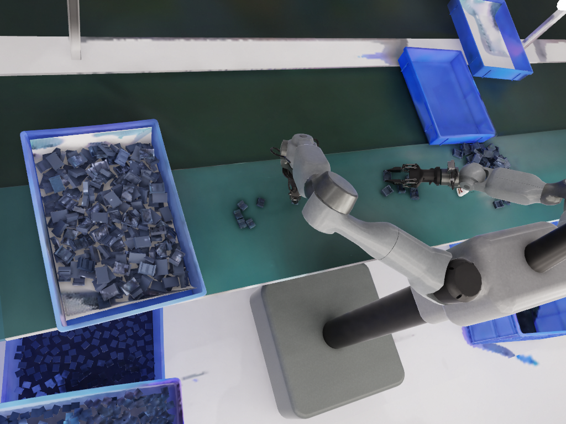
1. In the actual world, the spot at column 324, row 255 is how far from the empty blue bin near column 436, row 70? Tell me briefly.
Somewhere around 1.12 m.
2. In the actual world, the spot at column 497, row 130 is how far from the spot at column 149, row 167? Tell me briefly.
Somewhere around 1.58 m.
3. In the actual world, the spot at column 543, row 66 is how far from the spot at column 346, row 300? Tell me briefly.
Somewhere around 1.61 m.
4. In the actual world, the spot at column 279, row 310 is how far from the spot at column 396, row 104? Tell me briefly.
Somewhere around 1.01 m.
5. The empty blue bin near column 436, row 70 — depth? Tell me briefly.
2.20 m, roughly.
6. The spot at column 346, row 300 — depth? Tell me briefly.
Looks like 2.21 m.
